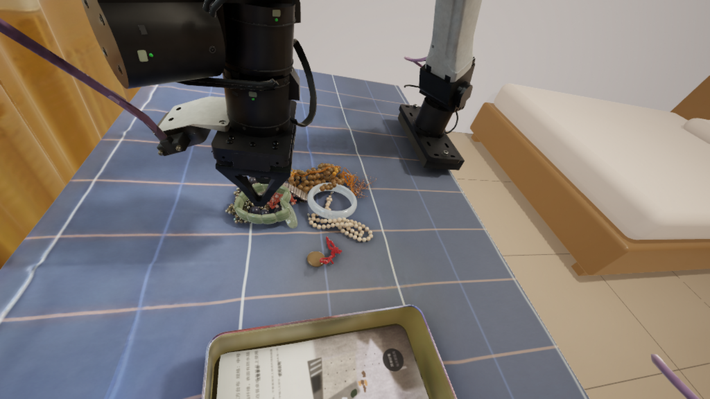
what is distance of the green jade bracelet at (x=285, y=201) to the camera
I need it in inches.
The camera sees the green jade bracelet at (x=285, y=201) at a depth of 15.3 in.
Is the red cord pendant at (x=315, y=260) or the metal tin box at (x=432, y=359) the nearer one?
Weighing the red cord pendant at (x=315, y=260) against the metal tin box at (x=432, y=359) for camera distance, the nearer is the metal tin box.
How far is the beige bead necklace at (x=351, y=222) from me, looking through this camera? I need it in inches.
The z-distance from the camera to the beige bead necklace at (x=351, y=222) is 16.5 in.
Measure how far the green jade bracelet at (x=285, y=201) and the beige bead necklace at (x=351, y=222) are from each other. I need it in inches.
The estimated distance from the beige bead necklace at (x=351, y=222) to the green jade bracelet at (x=285, y=201) is 3.9 in.
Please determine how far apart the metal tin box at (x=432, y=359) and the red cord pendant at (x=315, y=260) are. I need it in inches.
The distance from the metal tin box at (x=432, y=359) to the red cord pendant at (x=315, y=260) is 6.8 in.
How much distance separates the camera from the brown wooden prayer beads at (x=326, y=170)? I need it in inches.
Looking through the camera, the brown wooden prayer beads at (x=326, y=170) is about 18.5 in away.
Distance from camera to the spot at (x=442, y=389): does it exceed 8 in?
yes
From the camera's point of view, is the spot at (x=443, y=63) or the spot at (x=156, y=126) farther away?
Of the spot at (x=156, y=126) and the spot at (x=443, y=63), the more remote from the camera is the spot at (x=443, y=63).
